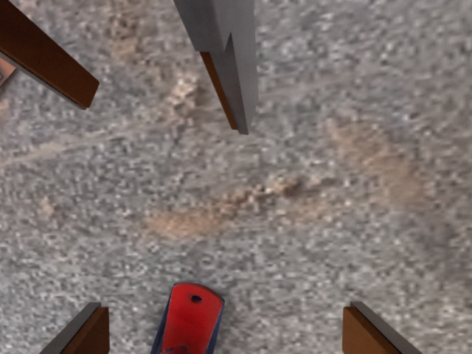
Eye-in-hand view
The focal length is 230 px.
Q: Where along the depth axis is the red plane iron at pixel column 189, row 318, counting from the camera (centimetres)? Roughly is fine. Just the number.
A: 15
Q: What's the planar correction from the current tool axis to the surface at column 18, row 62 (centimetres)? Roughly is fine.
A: left: 8; up: 9
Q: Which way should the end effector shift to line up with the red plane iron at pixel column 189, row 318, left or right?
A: left
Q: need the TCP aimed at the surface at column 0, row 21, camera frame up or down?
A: up
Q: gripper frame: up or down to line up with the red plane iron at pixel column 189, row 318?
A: down
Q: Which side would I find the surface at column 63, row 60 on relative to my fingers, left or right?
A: left
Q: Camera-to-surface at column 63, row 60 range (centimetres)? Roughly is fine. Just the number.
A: 10
